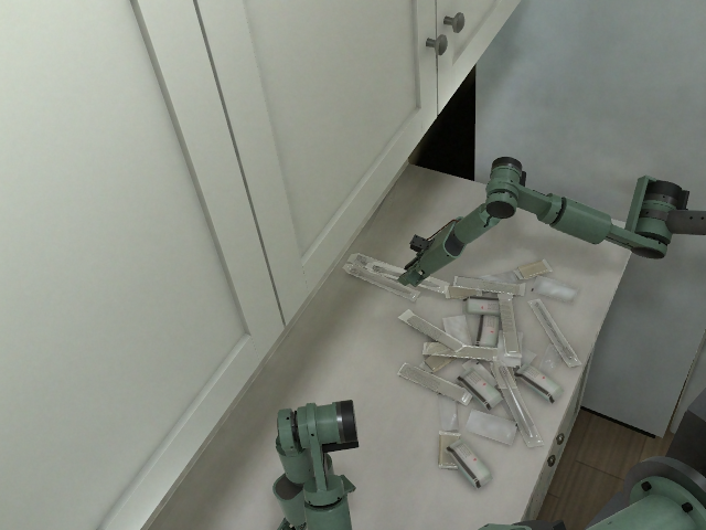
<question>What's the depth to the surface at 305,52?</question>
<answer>78 cm</answer>
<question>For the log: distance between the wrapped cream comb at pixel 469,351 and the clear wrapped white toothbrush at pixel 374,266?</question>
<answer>28 cm</answer>
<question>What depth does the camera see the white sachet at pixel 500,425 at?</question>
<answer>143 cm</answer>
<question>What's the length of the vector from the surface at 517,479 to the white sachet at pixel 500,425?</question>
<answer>11 cm</answer>
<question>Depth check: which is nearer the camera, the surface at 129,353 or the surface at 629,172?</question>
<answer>the surface at 129,353</answer>
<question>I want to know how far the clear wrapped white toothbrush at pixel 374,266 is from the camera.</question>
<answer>165 cm</answer>
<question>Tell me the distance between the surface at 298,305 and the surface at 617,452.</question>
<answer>176 cm</answer>
